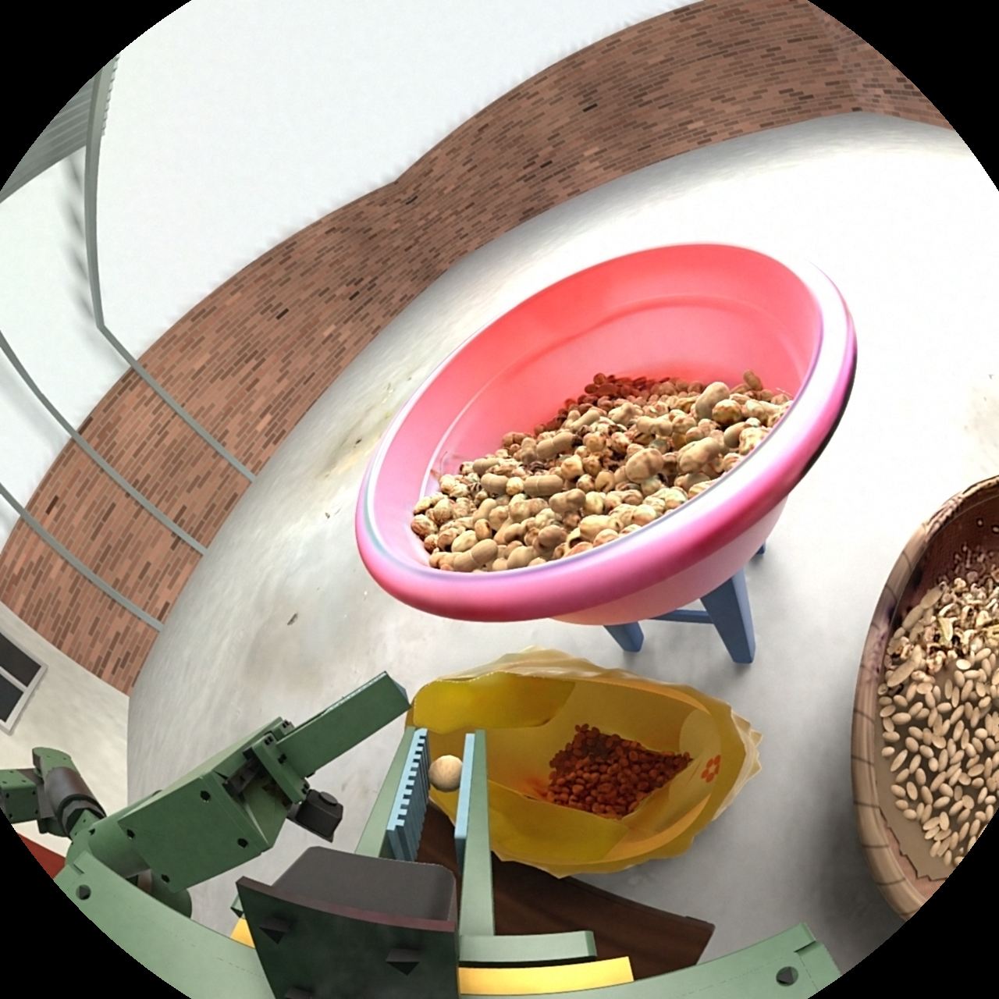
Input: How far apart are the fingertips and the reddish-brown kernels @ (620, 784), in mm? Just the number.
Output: 376
